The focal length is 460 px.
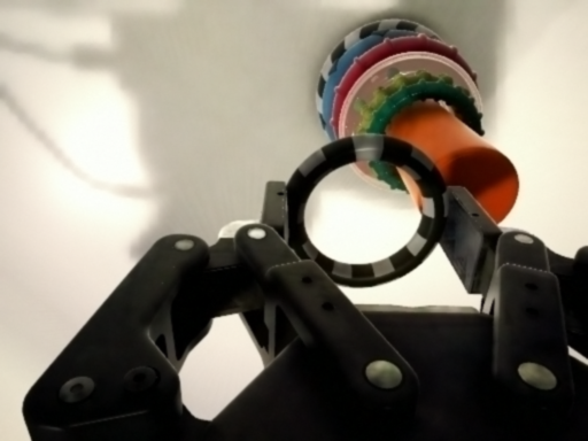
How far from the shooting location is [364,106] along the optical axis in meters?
0.251

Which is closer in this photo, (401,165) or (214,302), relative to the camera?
(214,302)

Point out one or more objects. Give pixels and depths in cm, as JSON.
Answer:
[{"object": "green ring", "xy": [401, 98], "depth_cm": 23.1}]

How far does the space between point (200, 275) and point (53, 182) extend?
328 mm

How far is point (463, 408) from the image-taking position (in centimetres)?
7.6

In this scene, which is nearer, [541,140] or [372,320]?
[372,320]

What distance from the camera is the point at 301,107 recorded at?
0.356 metres

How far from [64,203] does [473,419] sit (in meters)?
0.395

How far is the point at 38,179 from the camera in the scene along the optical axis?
0.383m

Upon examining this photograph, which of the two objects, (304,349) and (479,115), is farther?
(479,115)

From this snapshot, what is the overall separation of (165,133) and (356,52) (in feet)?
0.540

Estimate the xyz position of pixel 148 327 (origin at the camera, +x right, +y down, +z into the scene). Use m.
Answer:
(-0.028, 0.021, 0.089)

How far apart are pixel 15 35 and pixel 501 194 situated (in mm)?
344

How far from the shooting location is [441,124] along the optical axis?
0.206 meters

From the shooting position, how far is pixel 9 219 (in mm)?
401

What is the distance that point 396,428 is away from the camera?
7.3cm

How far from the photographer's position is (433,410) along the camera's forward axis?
0.249 feet

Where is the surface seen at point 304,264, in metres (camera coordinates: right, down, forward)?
(0.002, 0.010, 0.100)
